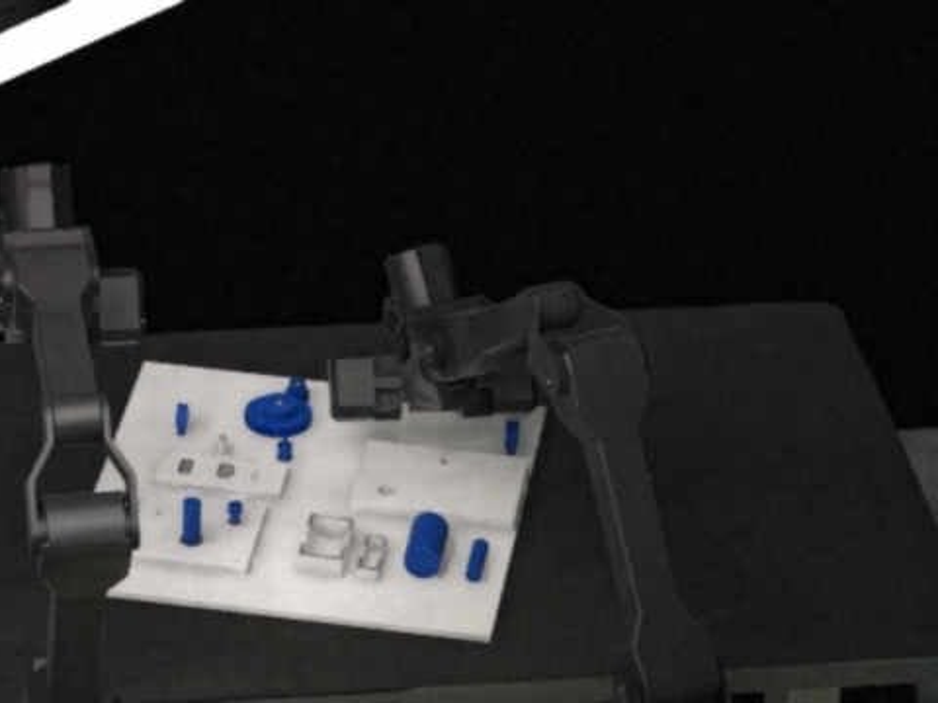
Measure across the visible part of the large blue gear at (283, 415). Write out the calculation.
Actual size ~ 6.2 cm
Edges: (244, 415), (312, 415)
Size in the image = 312 - 244 = 68 px
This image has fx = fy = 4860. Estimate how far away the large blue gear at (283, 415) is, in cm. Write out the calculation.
Distance from the camera = focal length * actual size / size in the image = 4860 * 6.2 / 68 = 443.1 cm
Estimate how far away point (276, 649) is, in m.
4.205
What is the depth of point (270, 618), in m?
4.246
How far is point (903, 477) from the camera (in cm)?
446.9
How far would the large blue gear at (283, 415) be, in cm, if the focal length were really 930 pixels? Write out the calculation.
Distance from the camera = focal length * actual size / size in the image = 930 * 6.2 / 68 = 84.8 cm
